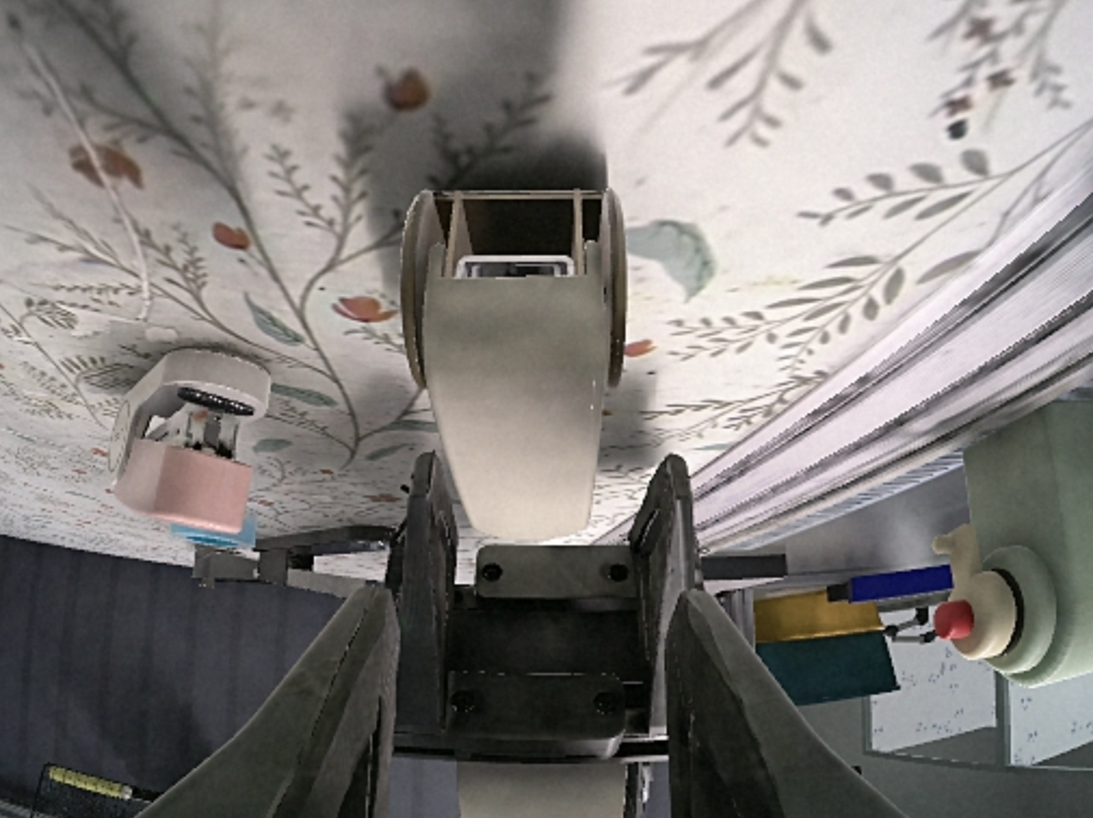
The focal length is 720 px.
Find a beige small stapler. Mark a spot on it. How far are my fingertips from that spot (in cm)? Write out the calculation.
Where the fingertips would meet: pixel (536, 625), depth ≈ 9.4 cm
Beige small stapler: pixel (492, 381), depth ≈ 8.3 cm
Forward = object depth - fingertip depth = 8.3 - 9.4 = -1.1 cm
Right of the fingertips ≈ -0.5 cm
Down from the fingertips ≈ -3.5 cm
Straight-line distance = √(forward² + right² + down²) = √((-1.1)² + (-0.5)² + (-3.5)²) = 3.7 cm
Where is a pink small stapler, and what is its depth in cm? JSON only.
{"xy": [200, 470], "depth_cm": 13.9}
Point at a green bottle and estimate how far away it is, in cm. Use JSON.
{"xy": [1029, 591], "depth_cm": 16.8}
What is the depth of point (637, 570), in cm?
20.2
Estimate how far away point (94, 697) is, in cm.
69.4
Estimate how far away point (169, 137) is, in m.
0.089
